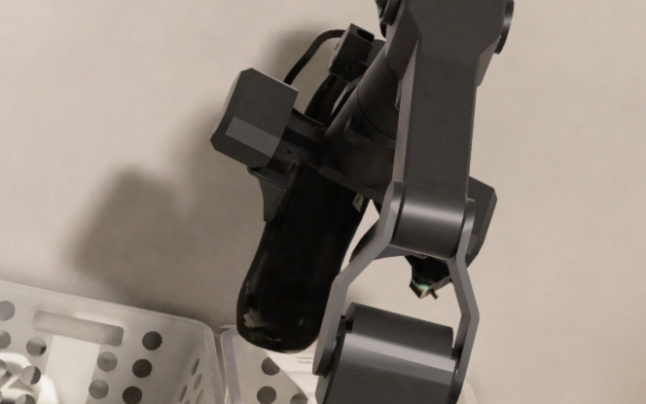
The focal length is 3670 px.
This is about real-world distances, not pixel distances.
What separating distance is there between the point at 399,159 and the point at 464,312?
99mm

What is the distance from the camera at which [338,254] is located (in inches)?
95.12

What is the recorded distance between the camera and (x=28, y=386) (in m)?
2.641

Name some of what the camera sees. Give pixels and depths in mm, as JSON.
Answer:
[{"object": "white perforated basket", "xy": [161, 388], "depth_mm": 2656}]

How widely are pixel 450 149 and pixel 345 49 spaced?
25.7 cm

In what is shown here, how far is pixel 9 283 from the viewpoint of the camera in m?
2.621

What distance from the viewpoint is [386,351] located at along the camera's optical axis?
207.2 centimetres

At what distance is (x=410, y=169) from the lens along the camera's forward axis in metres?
2.103

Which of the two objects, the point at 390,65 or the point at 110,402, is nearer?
the point at 390,65

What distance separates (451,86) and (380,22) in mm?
90

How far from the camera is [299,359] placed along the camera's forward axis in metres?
2.568

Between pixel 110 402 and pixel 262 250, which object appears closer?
pixel 262 250

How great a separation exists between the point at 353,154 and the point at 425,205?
0.239 metres

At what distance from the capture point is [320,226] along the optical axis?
2417mm

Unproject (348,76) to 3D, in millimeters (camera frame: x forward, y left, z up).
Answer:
(2362, -17, 81)

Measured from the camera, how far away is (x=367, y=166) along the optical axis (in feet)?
7.612

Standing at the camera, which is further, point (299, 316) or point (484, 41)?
point (299, 316)

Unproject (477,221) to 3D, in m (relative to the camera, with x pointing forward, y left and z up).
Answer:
(2.358, -0.099, -0.013)
